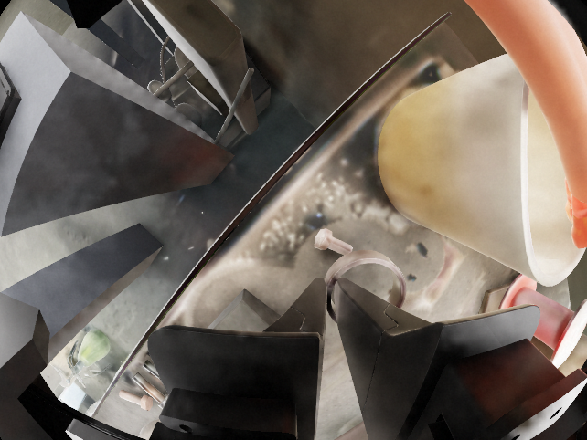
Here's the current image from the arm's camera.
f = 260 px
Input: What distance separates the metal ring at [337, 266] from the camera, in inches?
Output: 4.0 in
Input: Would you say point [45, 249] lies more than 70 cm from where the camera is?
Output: yep
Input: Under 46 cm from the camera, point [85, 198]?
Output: yep
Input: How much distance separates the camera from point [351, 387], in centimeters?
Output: 14.8 cm
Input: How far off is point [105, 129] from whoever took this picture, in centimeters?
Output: 17.5 cm
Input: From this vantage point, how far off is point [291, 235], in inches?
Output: 4.9 in
